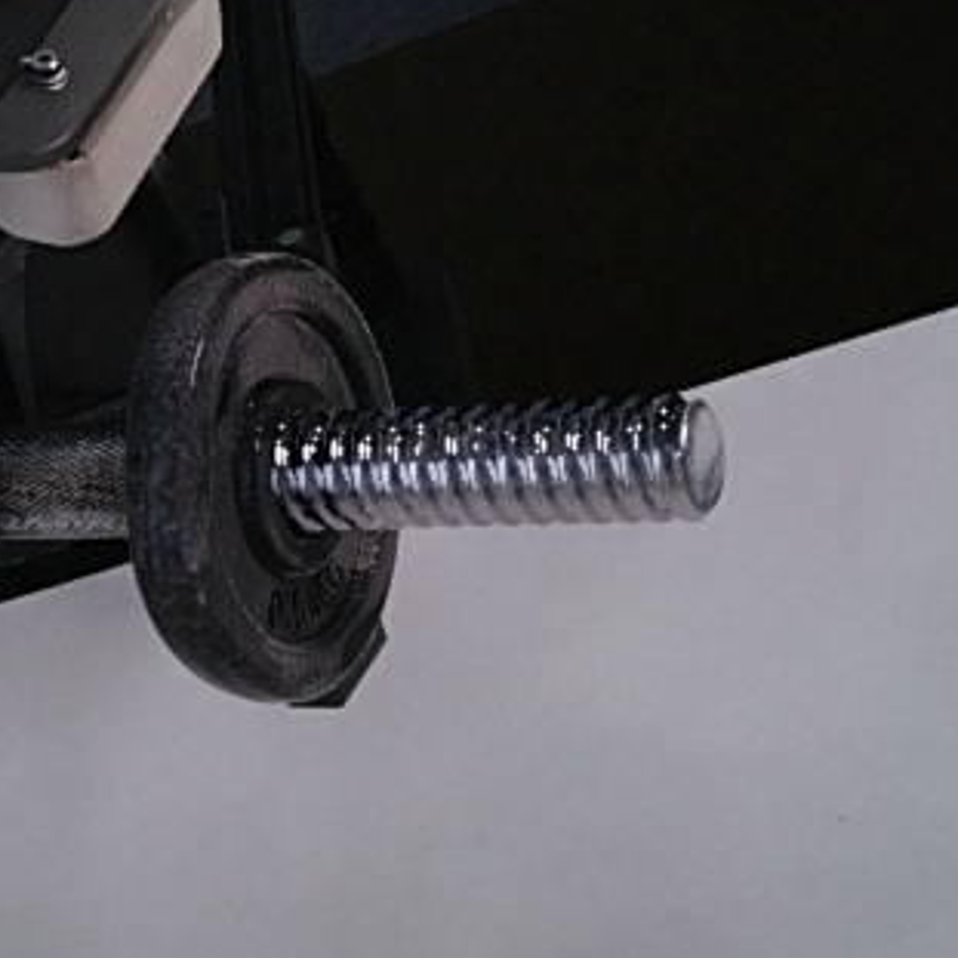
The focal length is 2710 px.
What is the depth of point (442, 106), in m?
2.410
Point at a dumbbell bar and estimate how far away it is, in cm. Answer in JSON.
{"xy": [673, 466], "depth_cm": 50.2}
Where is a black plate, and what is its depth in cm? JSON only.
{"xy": [328, 599], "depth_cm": 57.0}
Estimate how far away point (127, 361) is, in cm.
84.6
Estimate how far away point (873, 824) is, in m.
0.659
